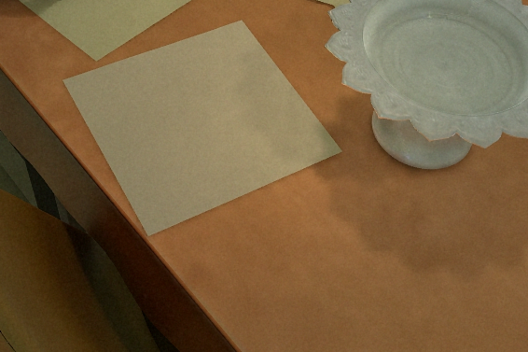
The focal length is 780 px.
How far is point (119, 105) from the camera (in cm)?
104.8
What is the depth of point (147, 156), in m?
1.000
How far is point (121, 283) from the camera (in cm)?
115.4
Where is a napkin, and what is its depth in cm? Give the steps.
Position in the image: (175, 108)
Edges: (105, 158), (286, 79)
Apparent size = √((286 - 105)² + (158 - 79)²) = 197 px
Actual size ≈ 27.7 cm
Depth = focal length × actual size / apparent size = 780 × 27.7 / 197 = 109.7 cm
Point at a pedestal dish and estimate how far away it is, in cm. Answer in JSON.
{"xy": [493, 66], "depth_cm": 98.8}
